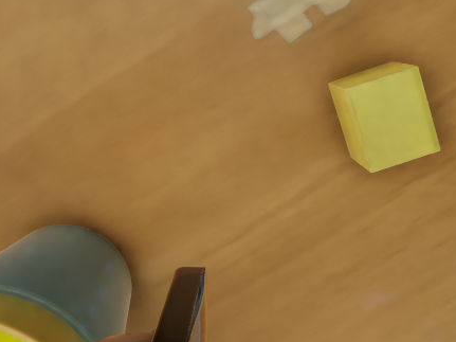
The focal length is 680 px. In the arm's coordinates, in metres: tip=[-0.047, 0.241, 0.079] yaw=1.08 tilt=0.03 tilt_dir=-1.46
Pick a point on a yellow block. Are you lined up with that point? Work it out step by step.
Yellow block: at (385, 110)
Spot straight below the gripper: (343, 149)
Gap right in the picture ≈ 0.013 m
Gap up in the picture ≈ 0.023 m
Picture right, in the arm's axes = (cos(yaw), sin(yaw)) = (cos(1.08), sin(1.08)) = (0.471, 0.882)
Picture up, in the arm's axes = (-sin(yaw), cos(yaw)) = (-0.882, 0.471)
Move = gap right × picture right + gap up × picture up = 0.013 × (0.471, 0.882) + 0.023 × (-0.882, 0.471) = (-0.014, 0.022) m
Goal = tip + move = (-0.047, 0.241) + (-0.014, 0.022) = (-0.061, 0.263) m
Length of the move = √((-0.014)² + 0.022²) = 0.026 m
Lined up (within 0.02 m)? 0.026 ≥ 0.02, so no
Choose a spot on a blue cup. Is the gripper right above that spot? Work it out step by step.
Blue cup: at (56, 258)
Spot straight below the gripper: (343, 149)
Gap right in the picture ≈ -0.108 m
Gap up in the picture ≈ -0.029 m
Picture right, in the arm's axes = (cos(yaw), sin(yaw)) = (cos(1.08), sin(1.08)) = (0.471, 0.882)
Picture up, in the arm's axes = (-sin(yaw), cos(yaw)) = (-0.882, 0.471)
Move = gap right × picture right + gap up × picture up = -0.108 × (0.471, 0.882) + (-0.029) × (-0.882, 0.471) = (-0.025, -0.109) m
Goal = tip + move = (-0.047, 0.241) + (-0.025, -0.109) = (-0.072, 0.132) m
Length of the move = √((-0.025)² + (-0.109)²) = 0.112 m
Lined up (within 0.02 m)? 0.112 ≥ 0.02, so no
